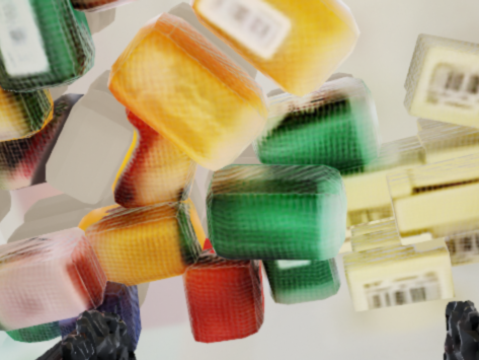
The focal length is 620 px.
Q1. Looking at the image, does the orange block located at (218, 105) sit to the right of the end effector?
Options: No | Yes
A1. No

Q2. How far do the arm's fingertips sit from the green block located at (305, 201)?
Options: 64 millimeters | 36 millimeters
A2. 64 millimeters

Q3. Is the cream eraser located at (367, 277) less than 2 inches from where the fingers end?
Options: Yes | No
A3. No

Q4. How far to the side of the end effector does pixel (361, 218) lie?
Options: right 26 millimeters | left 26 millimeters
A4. right 26 millimeters

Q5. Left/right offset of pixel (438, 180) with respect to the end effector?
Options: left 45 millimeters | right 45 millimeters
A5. right 45 millimeters

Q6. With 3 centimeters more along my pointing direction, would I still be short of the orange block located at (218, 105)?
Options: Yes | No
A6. Yes

